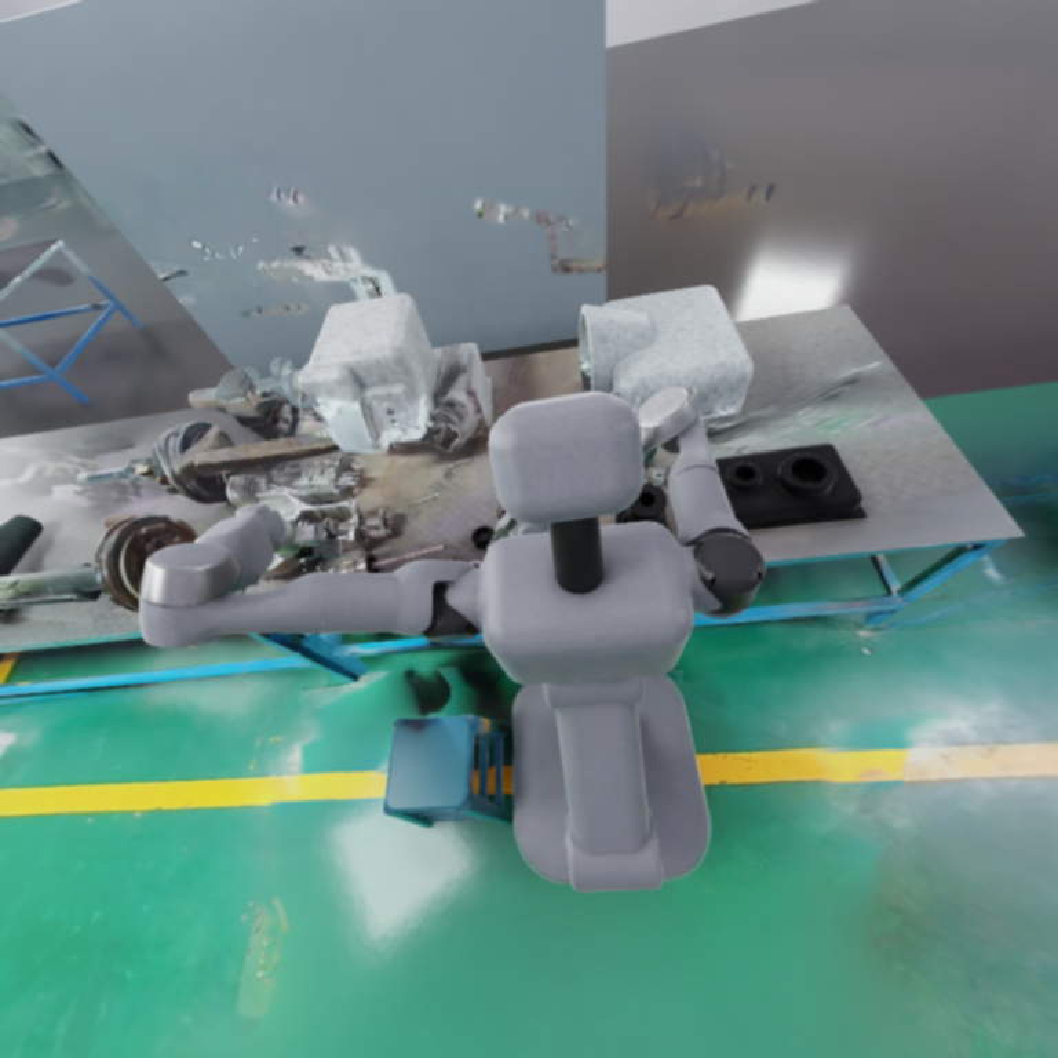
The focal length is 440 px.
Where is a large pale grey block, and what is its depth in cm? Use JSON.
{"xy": [387, 390], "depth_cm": 119.8}
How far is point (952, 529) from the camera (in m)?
1.089
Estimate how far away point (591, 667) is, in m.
0.672
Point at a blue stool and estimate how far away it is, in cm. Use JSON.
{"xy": [436, 756], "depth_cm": 124.4}
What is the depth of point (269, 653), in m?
2.003
